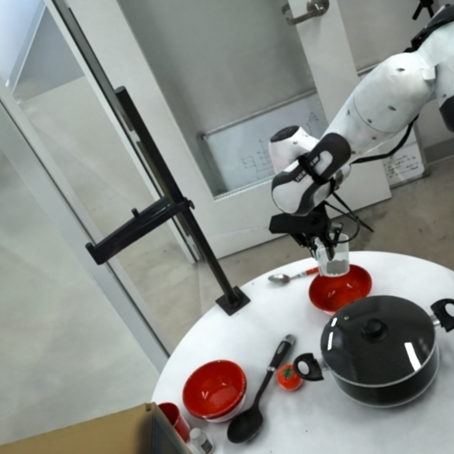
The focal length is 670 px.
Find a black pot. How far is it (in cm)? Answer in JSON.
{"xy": [411, 392], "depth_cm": 139.3}
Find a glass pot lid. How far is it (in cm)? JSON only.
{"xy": [372, 342], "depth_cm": 142.4}
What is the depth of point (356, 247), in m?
2.91
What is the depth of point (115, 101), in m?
2.73
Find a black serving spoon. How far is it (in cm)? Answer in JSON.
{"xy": [242, 426], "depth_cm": 156.1}
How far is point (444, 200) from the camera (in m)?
2.91
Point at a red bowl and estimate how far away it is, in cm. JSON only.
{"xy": [215, 394], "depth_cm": 165.5}
